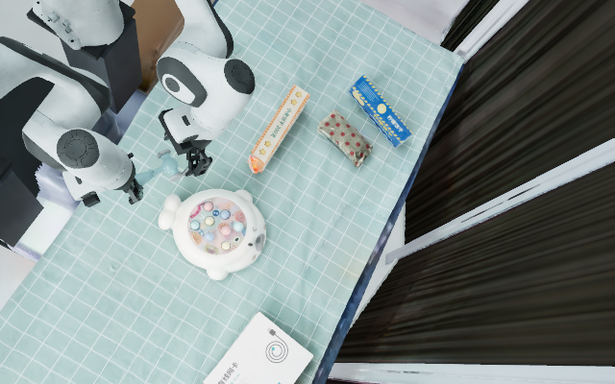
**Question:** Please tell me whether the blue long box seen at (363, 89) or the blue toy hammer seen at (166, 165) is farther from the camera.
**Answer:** blue long box

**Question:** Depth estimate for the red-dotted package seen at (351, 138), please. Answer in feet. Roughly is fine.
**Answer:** 5

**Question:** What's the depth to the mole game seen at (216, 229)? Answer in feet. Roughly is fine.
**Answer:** 5

